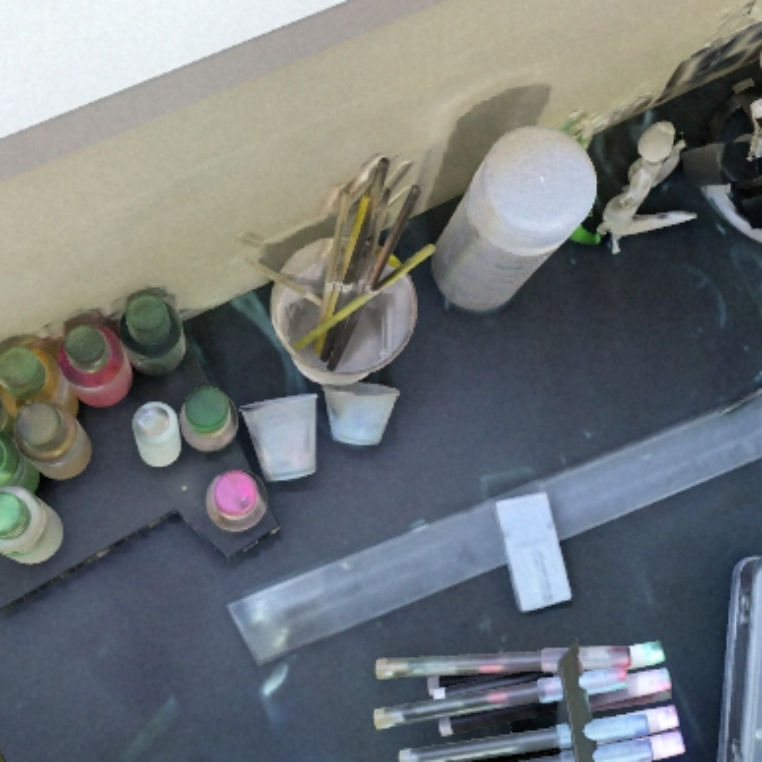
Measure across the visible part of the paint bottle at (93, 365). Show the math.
Physical size ≈ 3.7 cm
Opposite edges: (66, 379), (124, 350)
Size in pixels = √((124 − 66)² + (379 − 350)²) = 65 px
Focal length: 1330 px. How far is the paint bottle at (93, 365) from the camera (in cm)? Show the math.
Distance = focal length × physical size ÷ size in pixels = 1330 × 3.7 ÷ 65 = 75.7 cm
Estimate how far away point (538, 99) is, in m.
0.846
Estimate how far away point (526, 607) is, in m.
0.873
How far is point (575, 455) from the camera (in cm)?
91.7
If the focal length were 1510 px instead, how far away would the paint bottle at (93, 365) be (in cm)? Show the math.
Distance = focal length × physical size ÷ size in pixels = 1510 × 3.7 ÷ 65 = 86.0 cm
